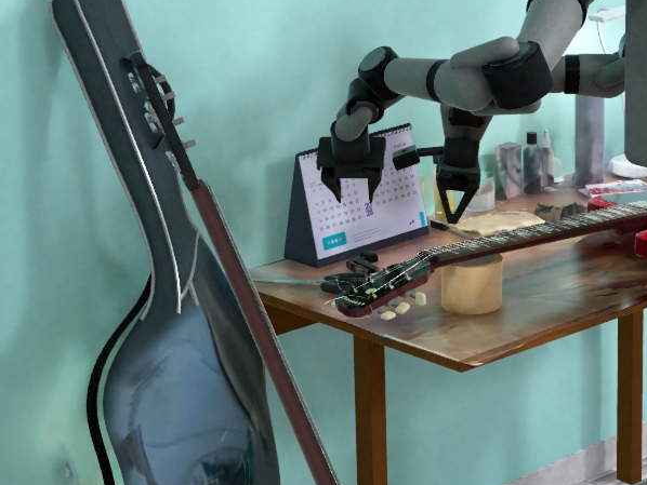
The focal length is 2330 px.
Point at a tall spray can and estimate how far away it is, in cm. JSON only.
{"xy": [591, 133], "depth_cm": 411.6}
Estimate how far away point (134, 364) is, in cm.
330.4
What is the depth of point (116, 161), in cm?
334.9
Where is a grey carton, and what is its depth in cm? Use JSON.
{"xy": [510, 173], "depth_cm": 407.4}
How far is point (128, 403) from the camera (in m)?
3.293
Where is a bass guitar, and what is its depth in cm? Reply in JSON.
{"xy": [326, 484], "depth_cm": 300.5}
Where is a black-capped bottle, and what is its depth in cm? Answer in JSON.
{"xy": [536, 183], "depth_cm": 410.5}
